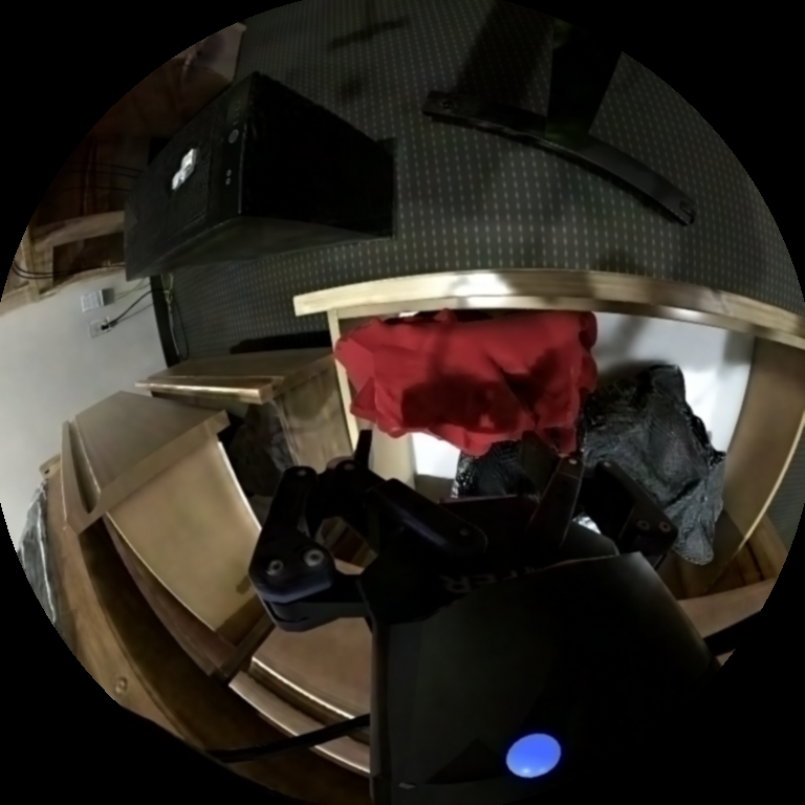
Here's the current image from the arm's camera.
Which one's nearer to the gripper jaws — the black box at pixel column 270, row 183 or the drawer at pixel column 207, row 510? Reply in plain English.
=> Checking the black box at pixel column 270, row 183 against the drawer at pixel column 207, row 510, the one nearer my gripper is the drawer.
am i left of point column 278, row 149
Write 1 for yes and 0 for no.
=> 0
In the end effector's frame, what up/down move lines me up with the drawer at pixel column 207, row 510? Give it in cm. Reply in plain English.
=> In gripper coordinates, the vertical correction needed to align with the drawer at pixel column 207, row 510 is 11.4 centimetres down.
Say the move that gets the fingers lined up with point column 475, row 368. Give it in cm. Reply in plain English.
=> Lining up the fingers on point column 475, row 368 means moving them 2.4 centimetres to the right and 3.5 centimetres up.
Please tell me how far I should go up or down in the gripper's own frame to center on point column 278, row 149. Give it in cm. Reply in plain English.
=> For the arm to point straight at point column 278, row 149, its up/down shift in the gripper frame is 31.4 centimetres up.
